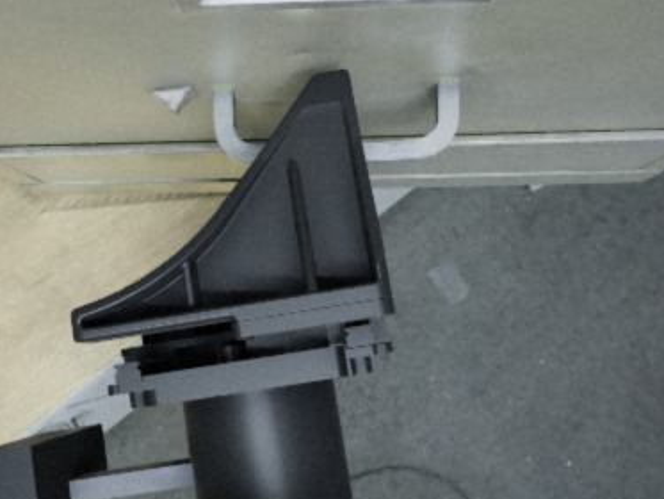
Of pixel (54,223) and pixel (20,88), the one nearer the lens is pixel (20,88).
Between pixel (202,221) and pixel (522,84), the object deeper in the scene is pixel (202,221).
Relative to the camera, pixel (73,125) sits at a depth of 397 mm.
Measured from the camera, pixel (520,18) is 277 mm away.
